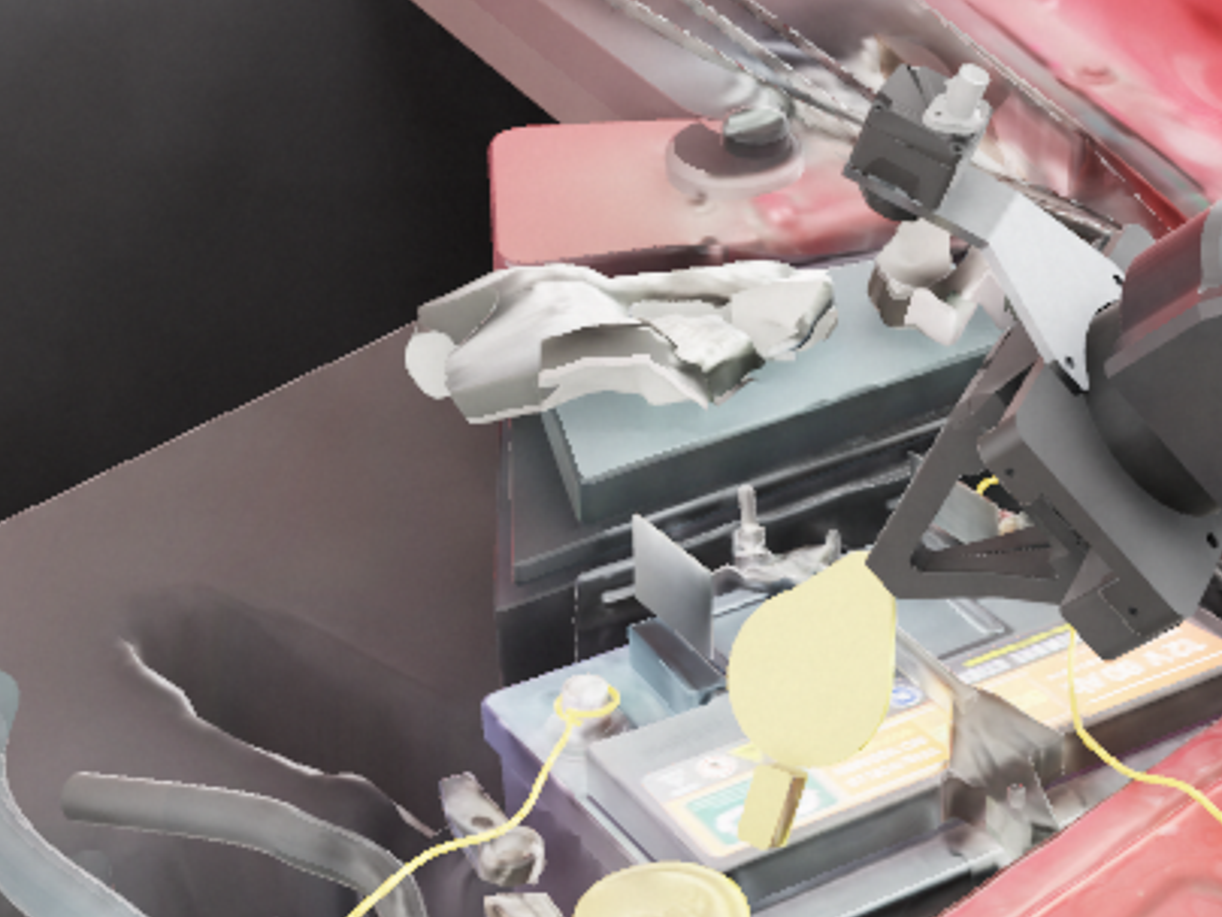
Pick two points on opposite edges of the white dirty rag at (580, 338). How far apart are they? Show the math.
Actual size: about 16.9 cm
Edges: (405, 351), (837, 321)
Size in pixels = sqrt((837 - 405)^2 + (351 - 321)^2) = 433 px
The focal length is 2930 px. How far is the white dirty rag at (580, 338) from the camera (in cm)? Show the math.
Depth = focal length * actual size / size in pixels = 2930 * 16.9 / 433 = 114.4 cm
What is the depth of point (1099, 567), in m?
0.705
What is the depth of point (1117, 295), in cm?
72.6
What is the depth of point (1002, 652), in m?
1.024
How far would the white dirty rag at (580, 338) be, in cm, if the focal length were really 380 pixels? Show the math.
Depth = focal length * actual size / size in pixels = 380 * 16.9 / 433 = 14.8 cm
